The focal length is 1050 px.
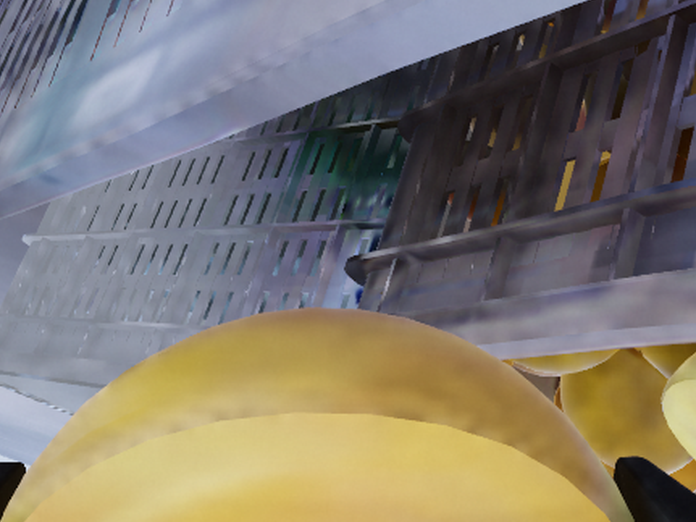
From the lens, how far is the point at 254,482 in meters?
0.092

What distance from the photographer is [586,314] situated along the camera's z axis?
303 millimetres

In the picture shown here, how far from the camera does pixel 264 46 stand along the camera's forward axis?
0.211 metres

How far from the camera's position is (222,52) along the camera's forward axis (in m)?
0.230

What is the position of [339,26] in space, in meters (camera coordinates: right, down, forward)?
(-0.001, -0.043, 0.187)

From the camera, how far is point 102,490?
93 mm

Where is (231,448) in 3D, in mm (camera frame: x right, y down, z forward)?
(-10, 15, 89)

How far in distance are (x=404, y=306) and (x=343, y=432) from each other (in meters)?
0.331

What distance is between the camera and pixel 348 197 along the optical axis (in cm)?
64.4

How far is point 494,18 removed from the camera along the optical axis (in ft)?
0.548

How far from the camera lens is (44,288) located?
85.7cm

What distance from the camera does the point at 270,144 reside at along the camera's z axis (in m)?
0.741

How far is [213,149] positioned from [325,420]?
71.1cm

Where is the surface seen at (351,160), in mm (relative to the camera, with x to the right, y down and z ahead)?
(2, -68, 698)
